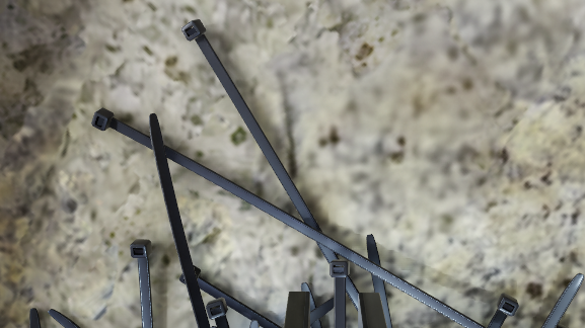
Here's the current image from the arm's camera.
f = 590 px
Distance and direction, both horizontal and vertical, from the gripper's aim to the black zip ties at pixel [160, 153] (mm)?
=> Left 69 millimetres, then up 51 millimetres.
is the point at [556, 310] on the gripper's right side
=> Yes.
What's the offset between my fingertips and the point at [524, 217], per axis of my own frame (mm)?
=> Right 80 millimetres, then up 23 millimetres, then forward 44 millimetres.
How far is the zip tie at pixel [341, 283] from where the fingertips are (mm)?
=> 31 millimetres.
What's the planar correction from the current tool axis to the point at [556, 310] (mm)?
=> Right 91 millimetres, then down 13 millimetres.
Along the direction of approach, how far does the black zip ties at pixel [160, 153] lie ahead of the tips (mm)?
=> 38 millimetres.
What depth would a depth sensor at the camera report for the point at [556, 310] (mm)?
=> 240 millimetres.
